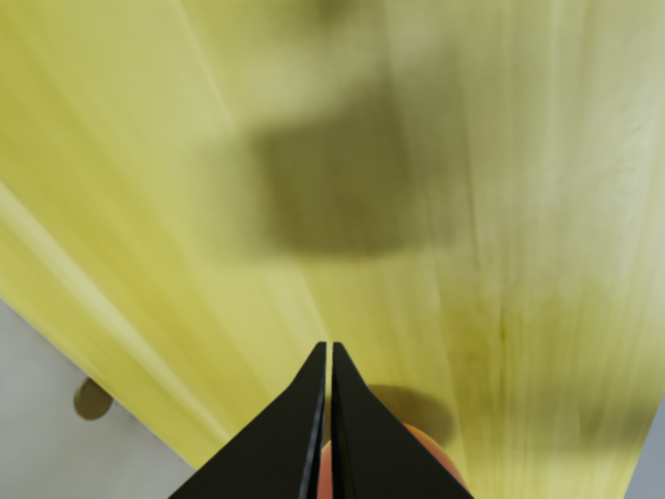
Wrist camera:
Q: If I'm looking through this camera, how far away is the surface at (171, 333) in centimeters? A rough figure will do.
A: 23
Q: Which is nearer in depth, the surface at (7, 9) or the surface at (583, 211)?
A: surface at (7, 9)
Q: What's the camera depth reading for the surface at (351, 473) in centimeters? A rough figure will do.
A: 5
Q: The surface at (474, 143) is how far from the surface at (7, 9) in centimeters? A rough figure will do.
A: 21
